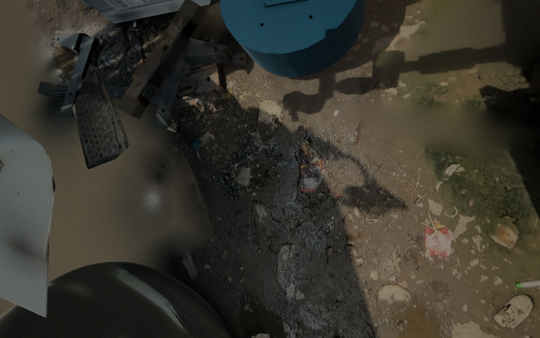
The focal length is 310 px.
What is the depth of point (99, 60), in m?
1.75
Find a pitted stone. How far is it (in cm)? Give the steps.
Location: (517, 312)
Edge pixels: (500, 325), (529, 297)
Apparent span = √((529 − 500)² + (325 − 297)²) = 40 px
Actual span ≈ 13.2 cm
Depth = focal length × actual span ÷ apparent span = 310 × 13.2 ÷ 40 = 102.3 cm
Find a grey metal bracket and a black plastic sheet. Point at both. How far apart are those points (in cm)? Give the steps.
Grey metal bracket: at (214, 54), depth ≈ 145.9 cm
Black plastic sheet: at (120, 63), depth ≈ 170.4 cm
Gap in the image plane ≈ 56.6 cm
Depth gap = 170.4 − 145.9 = 24.5 cm
Straight-line distance = √(gap in the image plane² + depth gap²) = √(56.6² + 24.5²) = 61.7 cm
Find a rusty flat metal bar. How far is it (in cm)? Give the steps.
Location: (175, 37)
Edge pixels: (127, 113), (197, 3)
Apparent span = √((197 − 127)² + (113 − 3)²) = 130 px
Actual span ≈ 63.2 cm
Depth = focal length × actual span ÷ apparent span = 310 × 63.2 ÷ 130 = 150.7 cm
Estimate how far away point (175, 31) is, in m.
1.49
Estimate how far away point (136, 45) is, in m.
1.69
